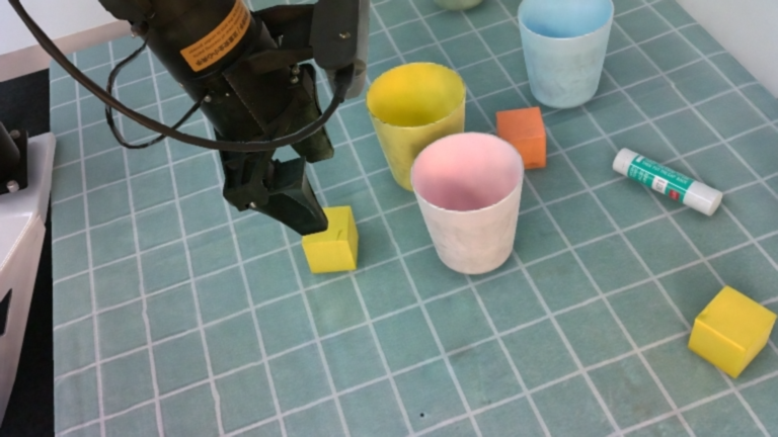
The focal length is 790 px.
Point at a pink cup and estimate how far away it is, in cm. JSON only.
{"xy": [455, 185], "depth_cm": 58.3}
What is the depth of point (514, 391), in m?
0.508
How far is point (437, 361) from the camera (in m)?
0.532
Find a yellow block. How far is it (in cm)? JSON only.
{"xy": [745, 328], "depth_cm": 47.4}
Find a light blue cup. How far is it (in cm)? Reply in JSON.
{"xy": [551, 38], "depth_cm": 60.9}
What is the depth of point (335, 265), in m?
0.589
